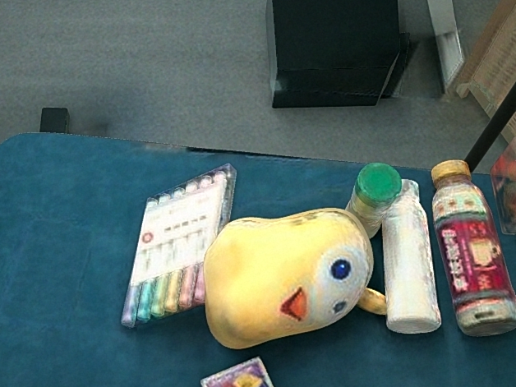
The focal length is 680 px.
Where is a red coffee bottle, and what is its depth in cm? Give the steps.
Location: (481, 259)
Opposite edges: (453, 176), (492, 335)
Size in the image = √((492 − 453)² + (335 − 176)²) = 164 px
Actual size ≈ 16.4 cm
Depth = focal length × actual size ÷ size in the image = 680 × 16.4 ÷ 164 = 68.0 cm
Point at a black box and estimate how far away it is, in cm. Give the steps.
Location: (312, 51)
Opposite edges: (267, 39), (399, 30)
Size in the image = √((399 − 267)² + (39 − 30)²) = 132 px
Actual size ≈ 31.9 cm
Depth = focal length × actual size ÷ size in the image = 680 × 31.9 ÷ 132 = 164.3 cm
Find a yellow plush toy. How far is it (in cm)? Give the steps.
Location: (295, 265)
Opposite edges: (204, 292), (372, 252)
Size in the image = √((372 − 204)² + (292 − 252)²) = 173 px
Actual size ≈ 16.6 cm
Depth = focal length × actual size ÷ size in the image = 680 × 16.6 ÷ 173 = 65.2 cm
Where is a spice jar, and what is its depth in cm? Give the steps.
Location: (364, 204)
Opposite edges: (354, 187), (390, 208)
Size in the image = √((390 − 354)² + (208 − 187)²) = 42 px
Actual size ≈ 4.1 cm
Depth = focal length × actual size ÷ size in the image = 680 × 4.1 ÷ 42 = 66.4 cm
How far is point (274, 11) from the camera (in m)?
1.657
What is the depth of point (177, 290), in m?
0.694
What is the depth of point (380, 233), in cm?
73.7
